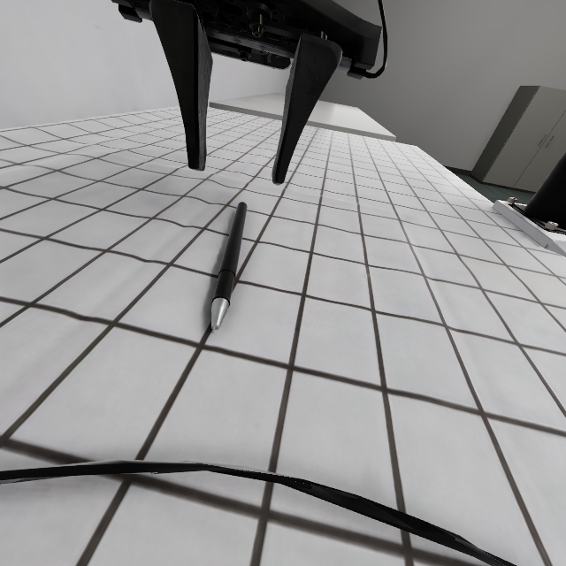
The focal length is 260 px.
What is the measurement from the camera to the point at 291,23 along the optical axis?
0.469 feet

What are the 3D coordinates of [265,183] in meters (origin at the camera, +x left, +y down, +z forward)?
(0.019, -0.108, 0.284)

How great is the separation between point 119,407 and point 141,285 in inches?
2.51

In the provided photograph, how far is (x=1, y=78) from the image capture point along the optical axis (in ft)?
0.928

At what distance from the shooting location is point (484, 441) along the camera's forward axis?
95 millimetres

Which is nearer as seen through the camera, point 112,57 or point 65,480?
point 65,480

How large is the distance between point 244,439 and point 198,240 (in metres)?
0.125

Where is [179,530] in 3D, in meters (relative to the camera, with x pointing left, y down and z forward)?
(0.026, 0.063, 0.066)

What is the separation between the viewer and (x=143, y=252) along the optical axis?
0.508 feet

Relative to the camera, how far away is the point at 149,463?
67 mm

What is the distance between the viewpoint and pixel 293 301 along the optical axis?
0.139m

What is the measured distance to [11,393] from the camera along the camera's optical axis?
8.5cm

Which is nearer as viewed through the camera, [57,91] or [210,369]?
[210,369]

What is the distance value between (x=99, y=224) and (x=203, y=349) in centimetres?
12.8

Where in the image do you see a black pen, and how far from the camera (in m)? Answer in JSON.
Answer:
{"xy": [220, 312], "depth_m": 0.116}

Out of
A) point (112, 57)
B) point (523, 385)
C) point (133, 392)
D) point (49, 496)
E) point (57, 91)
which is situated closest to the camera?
point (49, 496)

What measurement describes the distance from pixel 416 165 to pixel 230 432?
21.38 inches

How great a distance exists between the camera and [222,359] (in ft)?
0.351
